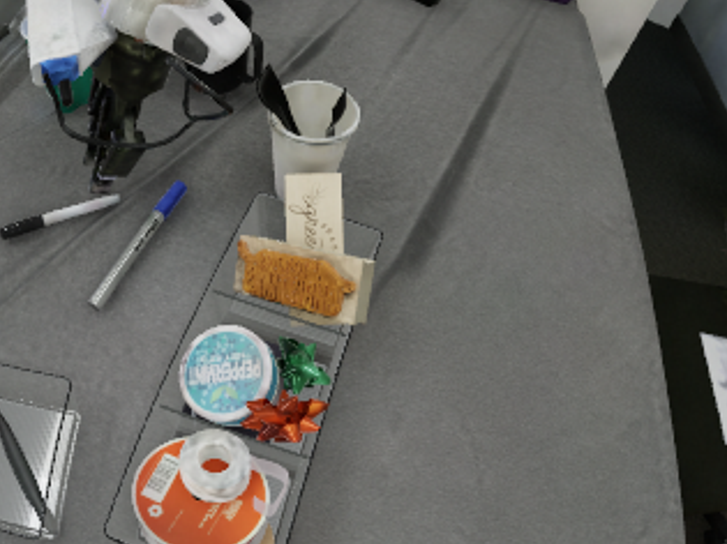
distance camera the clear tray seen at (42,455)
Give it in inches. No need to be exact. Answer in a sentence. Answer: Judging by eye, the clear tray seen at (42,455) is 16 inches from the camera.
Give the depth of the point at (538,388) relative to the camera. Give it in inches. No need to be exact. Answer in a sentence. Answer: The camera is separated from the point at (538,388) by 21 inches.
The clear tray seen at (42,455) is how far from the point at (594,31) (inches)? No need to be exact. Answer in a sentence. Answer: The distance of the point at (594,31) from the clear tray seen at (42,455) is about 51 inches.
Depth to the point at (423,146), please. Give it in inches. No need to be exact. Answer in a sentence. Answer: The z-distance from the camera to the point at (423,146) is 27 inches.
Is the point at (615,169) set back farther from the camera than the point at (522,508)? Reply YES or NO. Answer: YES
